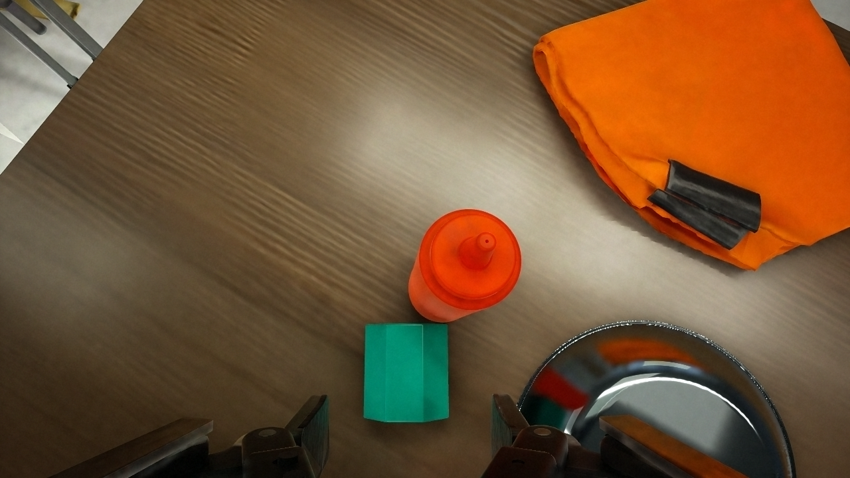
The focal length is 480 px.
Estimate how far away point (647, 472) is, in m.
0.099
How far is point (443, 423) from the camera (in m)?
0.230
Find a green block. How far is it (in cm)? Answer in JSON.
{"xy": [404, 362], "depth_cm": 19.9}
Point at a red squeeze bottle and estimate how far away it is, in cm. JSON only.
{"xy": [480, 275], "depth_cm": 15.1}
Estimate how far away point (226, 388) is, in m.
0.234
